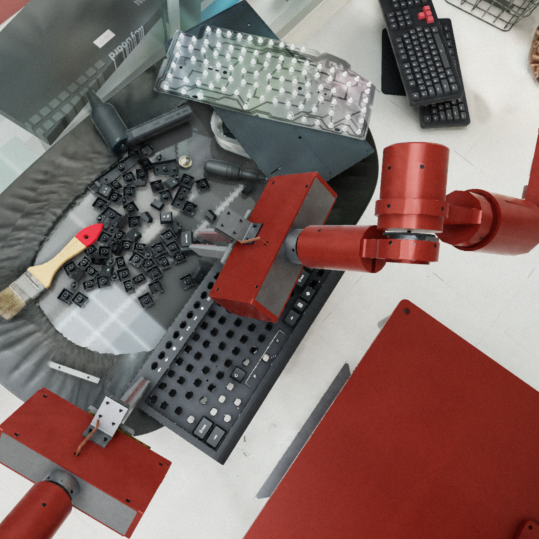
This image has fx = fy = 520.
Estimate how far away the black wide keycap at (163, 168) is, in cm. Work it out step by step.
Physical size ≈ 3.7 cm
Edges: (153, 170), (177, 166)
Apparent size = √((177 − 153)² + (170 − 166)²) = 24 px
Distance = focal length × physical size / apparent size = 520 × 3.7 / 24 = 80.2 cm
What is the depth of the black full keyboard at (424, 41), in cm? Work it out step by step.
Physical size ≈ 13.1 cm
Edges: (393, 51), (444, 36)
Apparent size = √((444 − 393)² + (51 − 36)²) = 53 px
Distance = focal length × physical size / apparent size = 520 × 13.1 / 53 = 128.5 cm
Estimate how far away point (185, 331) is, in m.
0.696
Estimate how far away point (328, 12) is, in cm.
136.1
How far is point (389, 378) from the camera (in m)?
0.906
